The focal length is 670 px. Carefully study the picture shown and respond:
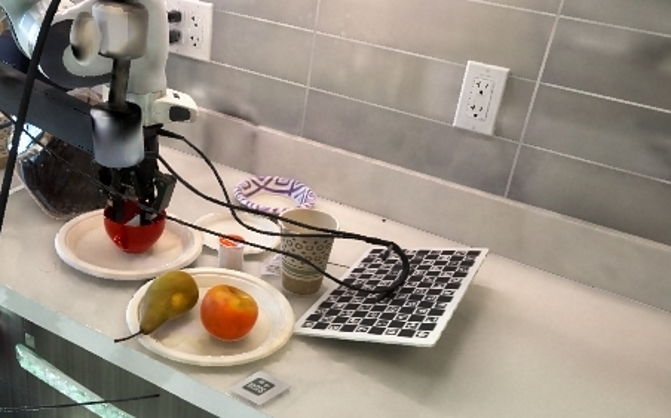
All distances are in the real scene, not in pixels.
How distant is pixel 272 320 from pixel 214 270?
0.13 metres

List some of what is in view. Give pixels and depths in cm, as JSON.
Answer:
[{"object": "checkered calibration board", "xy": [435, 285], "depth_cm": 96.1}, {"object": "green fruit", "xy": [171, 301], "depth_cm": 84.4}, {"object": "round fruit", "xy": [227, 301], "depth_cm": 82.0}]

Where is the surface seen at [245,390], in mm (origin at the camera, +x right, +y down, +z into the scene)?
(-106, 213, 773)

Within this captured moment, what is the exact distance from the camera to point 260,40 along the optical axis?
1280mm

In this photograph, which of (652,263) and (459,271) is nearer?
(459,271)

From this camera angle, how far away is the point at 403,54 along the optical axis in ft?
3.84

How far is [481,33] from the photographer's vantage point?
110.5cm

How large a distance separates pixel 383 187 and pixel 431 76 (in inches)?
8.62

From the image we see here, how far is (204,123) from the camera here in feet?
4.53

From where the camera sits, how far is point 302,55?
1253mm

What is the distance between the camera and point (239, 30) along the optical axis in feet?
4.24

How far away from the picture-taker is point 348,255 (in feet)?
3.67

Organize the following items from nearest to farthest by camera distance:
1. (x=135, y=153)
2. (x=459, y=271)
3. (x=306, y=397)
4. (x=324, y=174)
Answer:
(x=135, y=153) → (x=306, y=397) → (x=459, y=271) → (x=324, y=174)

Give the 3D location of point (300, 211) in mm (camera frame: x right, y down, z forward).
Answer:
(-53, 4, 994)

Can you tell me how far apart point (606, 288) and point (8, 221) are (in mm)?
985

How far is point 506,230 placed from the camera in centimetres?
117.6

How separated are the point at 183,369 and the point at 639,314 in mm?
718
